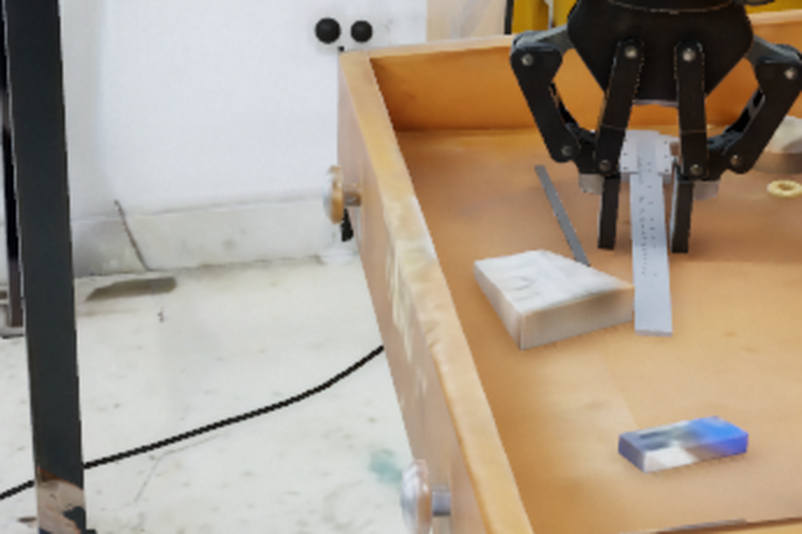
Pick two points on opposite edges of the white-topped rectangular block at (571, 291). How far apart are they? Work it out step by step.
Real span ≈ 5.8 cm
Edge pixels: (493, 307), (623, 281)
Apparent span = √((623 − 493)² + (307 − 281)²) = 133 px
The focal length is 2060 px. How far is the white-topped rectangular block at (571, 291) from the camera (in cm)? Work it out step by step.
Distance = focal length × real span / apparent span = 2060 × 5.8 / 133 = 89.8 cm
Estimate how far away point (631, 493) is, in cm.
78.0
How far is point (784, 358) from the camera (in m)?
0.880
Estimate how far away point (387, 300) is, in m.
0.915
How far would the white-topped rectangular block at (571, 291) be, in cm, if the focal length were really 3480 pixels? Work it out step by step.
Distance = focal length × real span / apparent span = 3480 × 5.8 / 133 = 151.8 cm
